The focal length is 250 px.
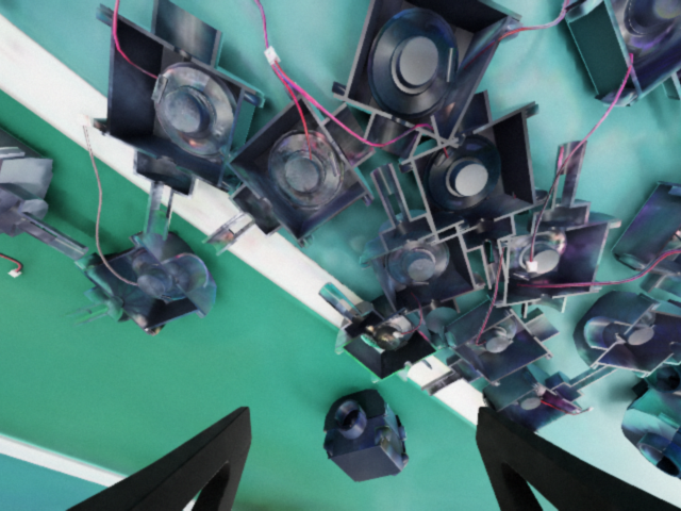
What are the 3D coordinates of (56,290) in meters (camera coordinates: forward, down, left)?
(0.231, 0.029, 0.239)

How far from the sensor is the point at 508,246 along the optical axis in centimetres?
15.3

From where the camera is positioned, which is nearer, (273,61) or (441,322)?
(273,61)

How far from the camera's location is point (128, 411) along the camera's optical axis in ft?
1.029

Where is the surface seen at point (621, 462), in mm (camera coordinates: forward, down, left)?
(321, 282, -387)

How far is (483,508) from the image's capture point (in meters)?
0.403

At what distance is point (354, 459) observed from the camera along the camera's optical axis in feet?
0.766

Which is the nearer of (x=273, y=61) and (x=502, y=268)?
(x=273, y=61)

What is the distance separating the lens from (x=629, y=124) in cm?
14.3

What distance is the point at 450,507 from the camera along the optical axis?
0.406m

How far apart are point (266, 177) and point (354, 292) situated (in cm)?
11.2

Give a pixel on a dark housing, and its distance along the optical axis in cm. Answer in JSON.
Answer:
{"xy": [177, 60], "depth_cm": 14.4}

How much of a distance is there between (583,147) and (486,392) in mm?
235

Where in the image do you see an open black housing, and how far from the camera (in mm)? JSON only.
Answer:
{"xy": [279, 177], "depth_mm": 161}

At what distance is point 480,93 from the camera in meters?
0.119

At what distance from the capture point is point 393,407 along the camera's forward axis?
0.287m

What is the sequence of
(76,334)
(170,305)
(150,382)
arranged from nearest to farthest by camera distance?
1. (170,305)
2. (76,334)
3. (150,382)

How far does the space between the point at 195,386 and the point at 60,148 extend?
0.790 ft

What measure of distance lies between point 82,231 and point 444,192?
0.265 m
